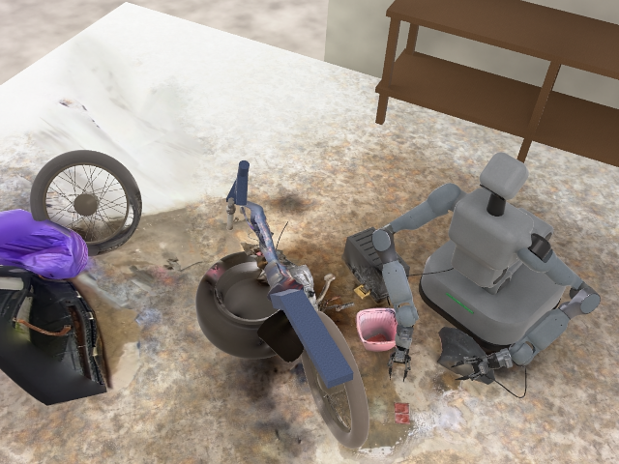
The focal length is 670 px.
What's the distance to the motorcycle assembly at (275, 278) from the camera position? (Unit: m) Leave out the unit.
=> 2.89
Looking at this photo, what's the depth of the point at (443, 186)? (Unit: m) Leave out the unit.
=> 2.88
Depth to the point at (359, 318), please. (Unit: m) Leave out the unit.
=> 3.21
